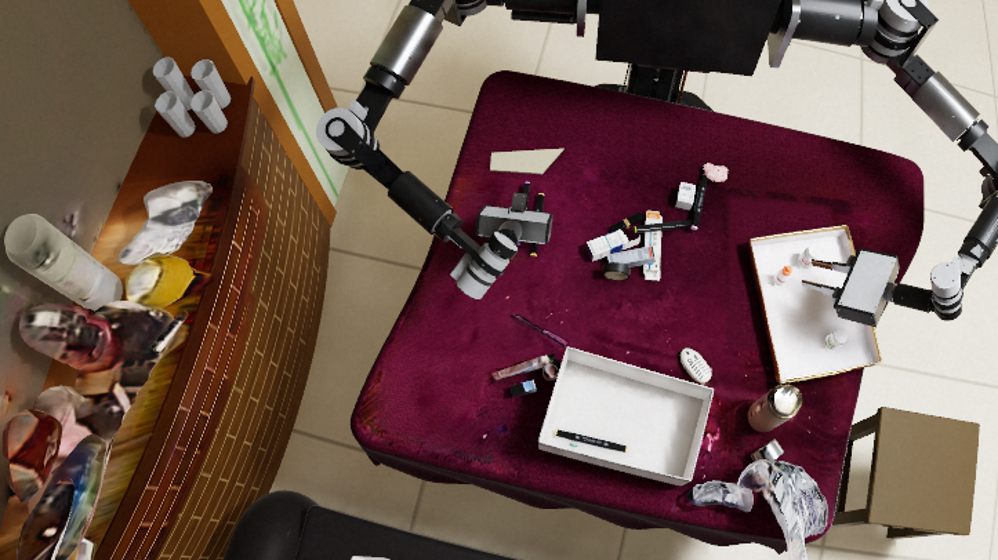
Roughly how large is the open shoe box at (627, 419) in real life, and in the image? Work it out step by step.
Real size ≈ 30.6 cm
Edge pixels: (551, 397), (700, 440)
Size in the image = √((700 - 551)² + (440 - 397)²) = 155 px
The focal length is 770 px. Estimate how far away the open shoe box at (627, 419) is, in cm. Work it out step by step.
Depth = focal length · real size / size in the image = 770 · 30.6 / 155 = 152.0 cm
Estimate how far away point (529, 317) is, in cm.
156.8
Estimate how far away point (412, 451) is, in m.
1.464
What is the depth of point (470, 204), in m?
1.668
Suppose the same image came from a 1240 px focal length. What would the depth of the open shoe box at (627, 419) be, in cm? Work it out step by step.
Depth = focal length · real size / size in the image = 1240 · 30.6 / 155 = 244.8 cm
